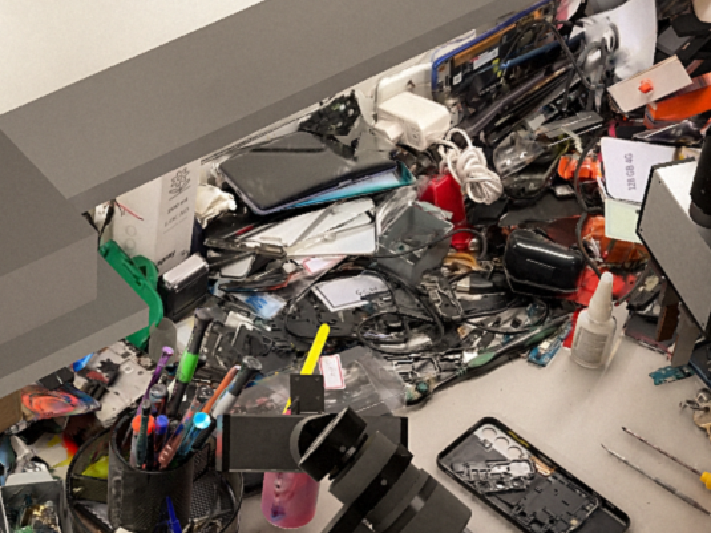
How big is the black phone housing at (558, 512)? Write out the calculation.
Real size ~ 5.3 cm
Edges: (534, 488), (575, 529)
Apparent size = sqrt((575 - 534)**2 + (529 - 488)**2) = 58 px
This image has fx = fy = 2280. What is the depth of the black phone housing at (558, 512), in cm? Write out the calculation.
Distance = focal length * real size / apparent size = 2280 * 5.3 / 58 = 208.3 cm
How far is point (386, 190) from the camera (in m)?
2.227
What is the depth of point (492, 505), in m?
1.997
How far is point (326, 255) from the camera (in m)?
2.155
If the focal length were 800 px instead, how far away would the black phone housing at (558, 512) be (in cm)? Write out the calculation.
Distance = focal length * real size / apparent size = 800 * 5.3 / 58 = 73.1 cm
